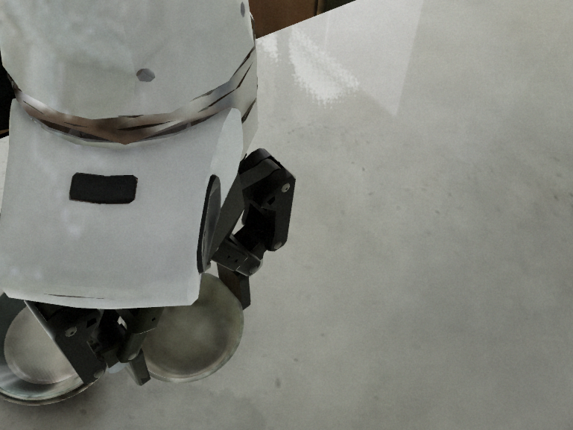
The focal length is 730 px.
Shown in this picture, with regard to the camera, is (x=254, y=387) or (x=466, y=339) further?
(x=466, y=339)

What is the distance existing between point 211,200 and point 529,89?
53.8cm

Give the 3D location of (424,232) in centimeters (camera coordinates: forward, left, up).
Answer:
(57.9, -10.9, -1.4)

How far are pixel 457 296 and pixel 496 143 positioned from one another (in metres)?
0.175

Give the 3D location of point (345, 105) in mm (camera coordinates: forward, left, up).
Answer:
(669, -54, 101)

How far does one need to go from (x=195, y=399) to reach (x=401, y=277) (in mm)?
175

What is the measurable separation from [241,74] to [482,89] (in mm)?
498

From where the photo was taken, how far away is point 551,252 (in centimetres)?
57.6

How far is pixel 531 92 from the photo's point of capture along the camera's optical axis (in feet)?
2.295

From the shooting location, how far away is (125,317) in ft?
1.200

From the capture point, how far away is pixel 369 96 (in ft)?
2.228

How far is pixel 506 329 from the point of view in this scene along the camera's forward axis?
52.9 cm

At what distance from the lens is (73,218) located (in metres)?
0.232

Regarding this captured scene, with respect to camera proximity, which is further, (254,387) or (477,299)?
(477,299)

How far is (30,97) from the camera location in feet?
0.779

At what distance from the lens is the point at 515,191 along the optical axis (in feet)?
2.016

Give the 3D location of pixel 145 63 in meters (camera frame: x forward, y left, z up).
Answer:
(0.219, 0.042, 0.046)

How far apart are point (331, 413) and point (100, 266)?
0.289m

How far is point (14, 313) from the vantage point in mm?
489

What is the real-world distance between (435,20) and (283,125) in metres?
0.238
